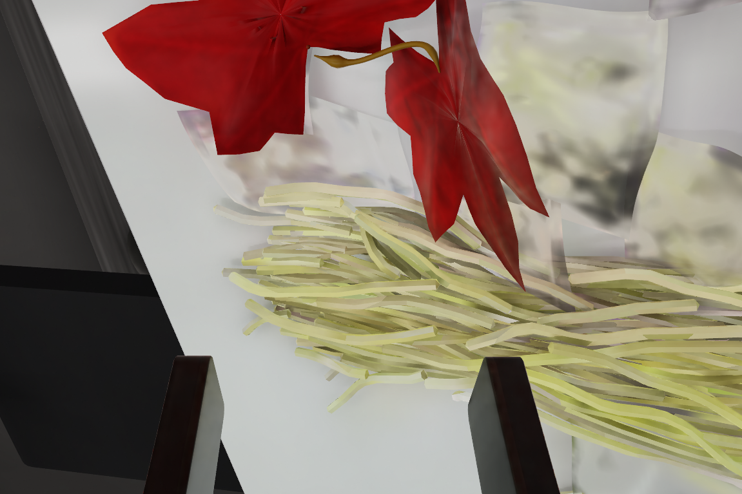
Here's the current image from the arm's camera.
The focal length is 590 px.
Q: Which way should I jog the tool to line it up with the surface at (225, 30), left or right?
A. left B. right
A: A
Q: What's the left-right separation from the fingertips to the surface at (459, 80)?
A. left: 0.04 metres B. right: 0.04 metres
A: B
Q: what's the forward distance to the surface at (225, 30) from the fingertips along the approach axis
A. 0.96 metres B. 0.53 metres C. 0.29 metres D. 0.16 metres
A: D
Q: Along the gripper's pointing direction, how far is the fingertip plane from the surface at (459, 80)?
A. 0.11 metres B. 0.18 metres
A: A
